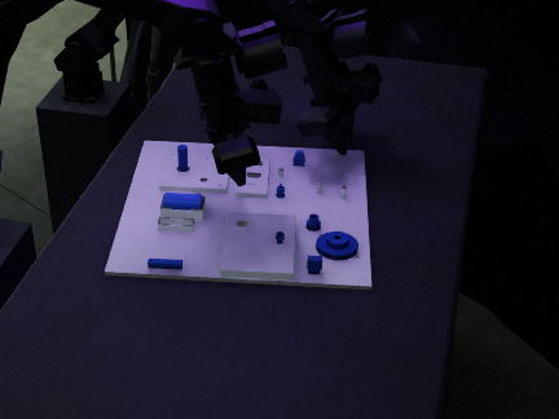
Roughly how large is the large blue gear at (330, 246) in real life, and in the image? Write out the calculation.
Physical size ≈ 6.3 cm
Endpoints: (315, 246), (358, 246)
Size in the image = 358 − 315 = 43 px
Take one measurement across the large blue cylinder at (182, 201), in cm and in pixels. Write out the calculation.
Physical size ≈ 6.1 cm
Endpoints: (163, 200), (202, 203)
Size in the image = √((202 − 163)² + (203 − 200)²) = 39 px
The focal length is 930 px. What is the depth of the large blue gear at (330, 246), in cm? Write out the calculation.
Depth = focal length × physical size ÷ size in the image = 930 × 6.3 ÷ 43 = 136.3 cm
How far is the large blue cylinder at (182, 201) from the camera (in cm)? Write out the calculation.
Depth = focal length × physical size ÷ size in the image = 930 × 6.1 ÷ 39 = 145.5 cm
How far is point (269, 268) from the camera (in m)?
1.325
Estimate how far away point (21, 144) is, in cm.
312.0
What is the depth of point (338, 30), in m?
1.443
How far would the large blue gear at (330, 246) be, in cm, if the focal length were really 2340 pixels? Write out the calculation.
Depth = focal length × physical size ÷ size in the image = 2340 × 6.3 ÷ 43 = 342.8 cm
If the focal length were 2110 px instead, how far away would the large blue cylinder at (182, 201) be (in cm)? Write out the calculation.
Depth = focal length × physical size ÷ size in the image = 2110 × 6.1 ÷ 39 = 330.0 cm
